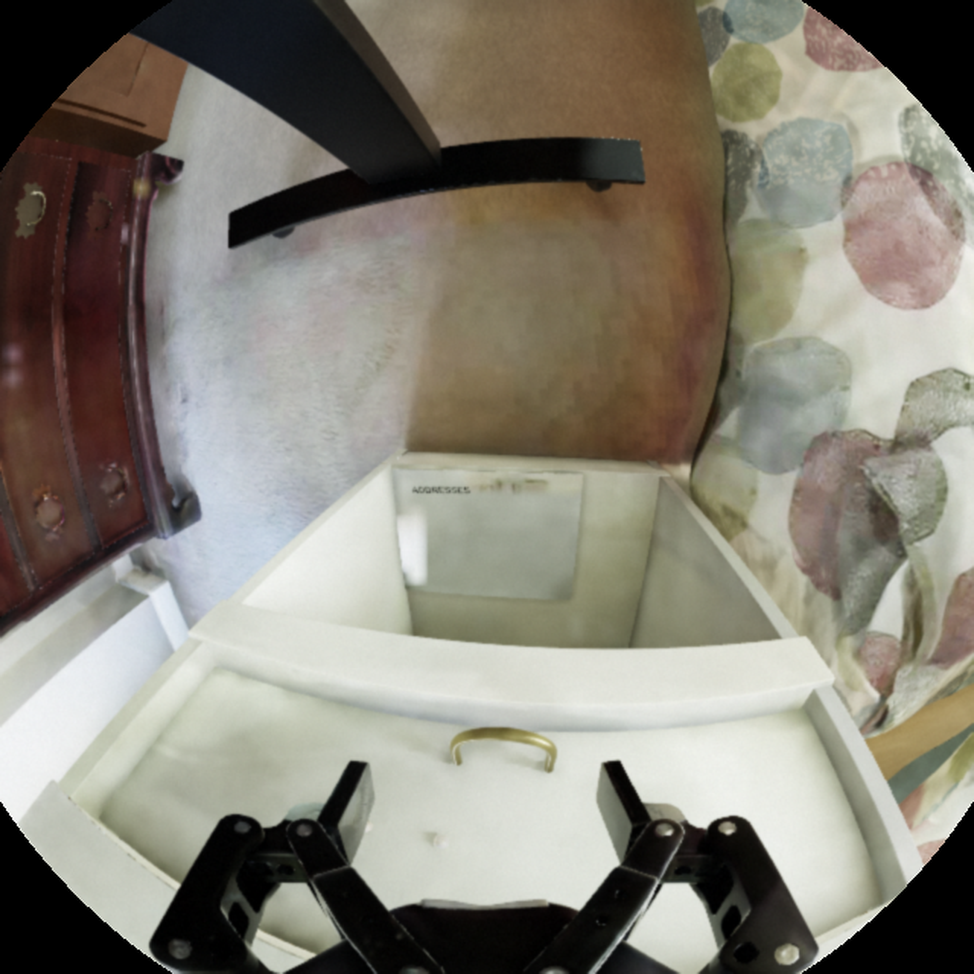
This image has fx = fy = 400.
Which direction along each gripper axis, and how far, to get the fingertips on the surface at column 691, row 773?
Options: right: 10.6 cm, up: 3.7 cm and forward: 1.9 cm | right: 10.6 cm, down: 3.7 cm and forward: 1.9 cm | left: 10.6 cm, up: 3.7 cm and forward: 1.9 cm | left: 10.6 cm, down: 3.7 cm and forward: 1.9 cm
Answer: right: 10.6 cm, down: 3.7 cm and forward: 1.9 cm
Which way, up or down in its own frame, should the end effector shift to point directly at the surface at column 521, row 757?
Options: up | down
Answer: down
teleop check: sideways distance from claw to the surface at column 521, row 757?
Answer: Right: 1.8 cm.
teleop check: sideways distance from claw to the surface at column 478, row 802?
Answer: Left: 0.3 cm.
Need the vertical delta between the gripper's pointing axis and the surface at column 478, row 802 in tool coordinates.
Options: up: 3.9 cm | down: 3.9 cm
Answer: down: 3.9 cm
